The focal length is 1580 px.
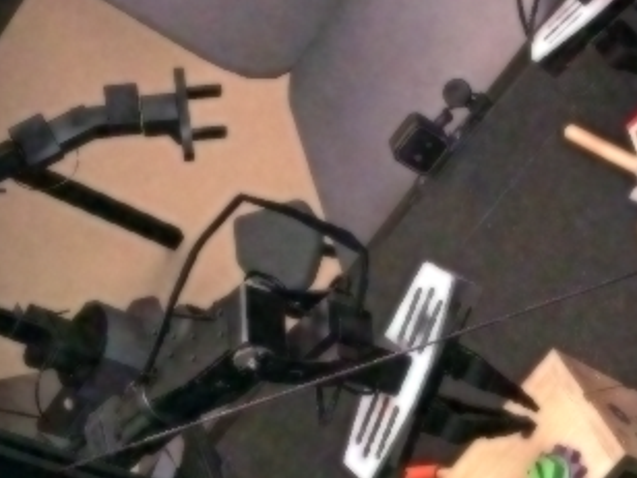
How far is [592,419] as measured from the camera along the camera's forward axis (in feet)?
3.733

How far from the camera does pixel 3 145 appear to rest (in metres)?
1.733

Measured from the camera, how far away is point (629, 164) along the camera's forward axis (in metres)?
1.369

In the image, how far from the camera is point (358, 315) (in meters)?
1.005

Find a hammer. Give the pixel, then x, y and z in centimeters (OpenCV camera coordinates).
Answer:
(627, 162), at (27.0, -6.7, 137.2)

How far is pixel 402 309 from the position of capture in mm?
1071

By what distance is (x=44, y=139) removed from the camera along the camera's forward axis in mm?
1736
